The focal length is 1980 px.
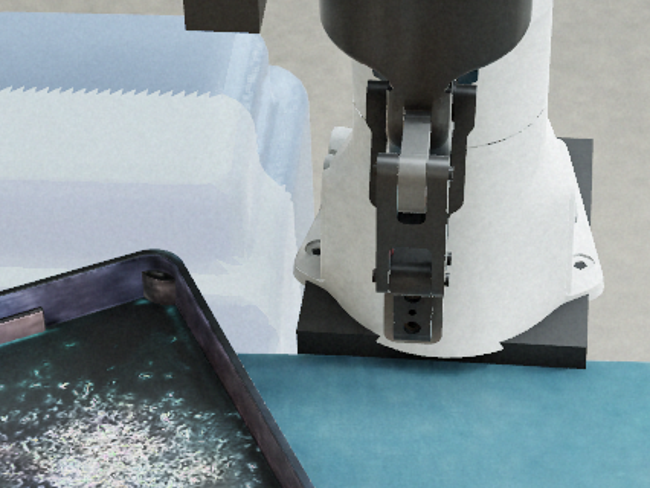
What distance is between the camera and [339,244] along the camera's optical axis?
3.820 ft

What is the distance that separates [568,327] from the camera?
1.16 m

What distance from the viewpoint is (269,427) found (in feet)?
3.54

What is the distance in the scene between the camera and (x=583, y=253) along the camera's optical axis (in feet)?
3.96

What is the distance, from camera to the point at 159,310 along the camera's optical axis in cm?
120.0

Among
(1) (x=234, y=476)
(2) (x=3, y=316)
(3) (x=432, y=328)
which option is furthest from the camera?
(2) (x=3, y=316)

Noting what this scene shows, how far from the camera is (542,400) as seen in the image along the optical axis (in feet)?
3.74

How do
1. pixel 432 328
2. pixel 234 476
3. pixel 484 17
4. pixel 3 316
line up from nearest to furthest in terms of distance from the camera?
1. pixel 484 17
2. pixel 432 328
3. pixel 234 476
4. pixel 3 316

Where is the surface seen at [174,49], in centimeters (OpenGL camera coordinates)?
(-10.4, 13.4, -137.5)

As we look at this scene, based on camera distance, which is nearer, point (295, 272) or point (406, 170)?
point (406, 170)

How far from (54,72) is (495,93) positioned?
0.41 metres

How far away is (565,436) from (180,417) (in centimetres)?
21.8

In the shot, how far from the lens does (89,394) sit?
1148 millimetres

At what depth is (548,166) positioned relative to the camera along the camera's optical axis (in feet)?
3.71

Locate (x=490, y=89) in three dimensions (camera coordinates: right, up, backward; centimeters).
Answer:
(8.8, 8.2, -105.4)

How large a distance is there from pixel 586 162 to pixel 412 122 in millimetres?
616

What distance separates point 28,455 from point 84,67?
34.5cm

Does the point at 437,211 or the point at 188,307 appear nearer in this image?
the point at 437,211

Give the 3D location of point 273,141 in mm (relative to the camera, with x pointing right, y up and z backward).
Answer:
(-36, 73, -1417)

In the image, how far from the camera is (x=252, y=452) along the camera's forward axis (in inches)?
43.52

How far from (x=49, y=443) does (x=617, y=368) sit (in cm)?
33.1

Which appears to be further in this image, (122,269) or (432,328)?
(122,269)

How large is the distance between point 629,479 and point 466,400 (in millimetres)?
108
